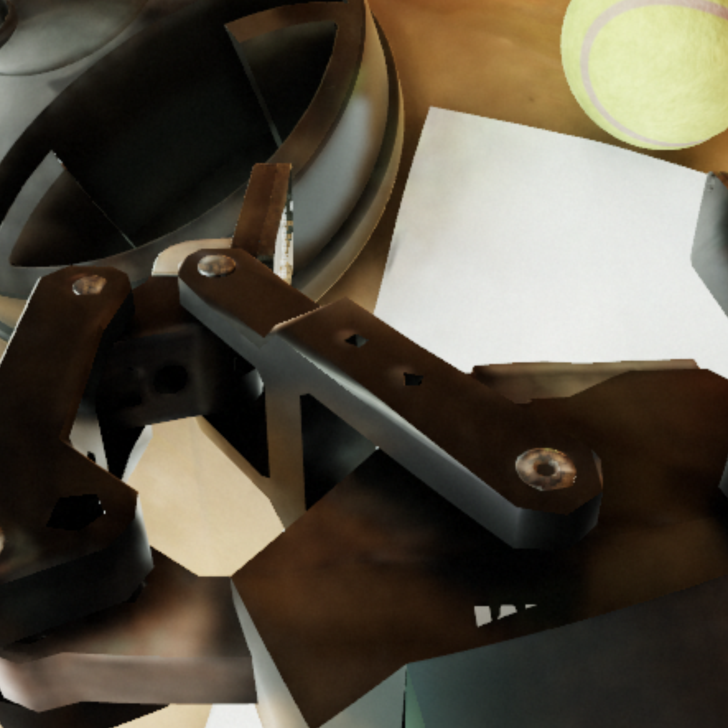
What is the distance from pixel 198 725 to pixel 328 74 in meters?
0.183

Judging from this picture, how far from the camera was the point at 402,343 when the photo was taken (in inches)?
3.68

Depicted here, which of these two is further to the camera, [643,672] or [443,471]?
[443,471]

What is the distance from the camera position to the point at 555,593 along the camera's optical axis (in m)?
0.073

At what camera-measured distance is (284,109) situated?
23.3 cm

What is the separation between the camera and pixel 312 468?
0.104 meters

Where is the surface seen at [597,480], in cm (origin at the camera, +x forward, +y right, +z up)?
(7.5, 2.1, -1.1)

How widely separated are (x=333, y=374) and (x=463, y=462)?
1.9 centimetres

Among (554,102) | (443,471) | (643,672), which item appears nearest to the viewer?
(643,672)

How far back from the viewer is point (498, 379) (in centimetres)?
10.2

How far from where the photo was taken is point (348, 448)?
10.7cm

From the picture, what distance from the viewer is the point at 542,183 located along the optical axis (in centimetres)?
24.6

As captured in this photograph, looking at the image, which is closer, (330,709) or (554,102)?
(330,709)

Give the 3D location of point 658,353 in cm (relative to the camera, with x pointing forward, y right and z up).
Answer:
(23.1, 8.3, 0.1)

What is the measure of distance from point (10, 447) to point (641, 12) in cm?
19.4

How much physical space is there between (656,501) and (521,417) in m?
0.017

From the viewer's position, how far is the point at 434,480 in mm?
81
